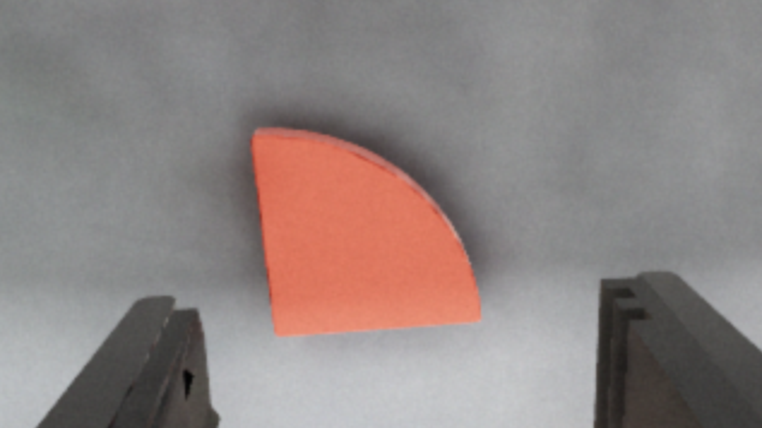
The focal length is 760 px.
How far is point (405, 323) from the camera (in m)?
0.095
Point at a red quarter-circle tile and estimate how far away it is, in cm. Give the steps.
Pixel: (397, 256)
Edge pixels: (262, 233), (449, 219)
Apparent size = √((449 − 262)² + (233 − 219)²) = 188 px
Physical size ≈ 2.3 cm
Distance from the camera = focal length × physical size / apparent size = 760 × 2.3 / 188 = 9.3 cm
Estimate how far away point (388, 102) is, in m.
0.092
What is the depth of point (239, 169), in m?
0.094
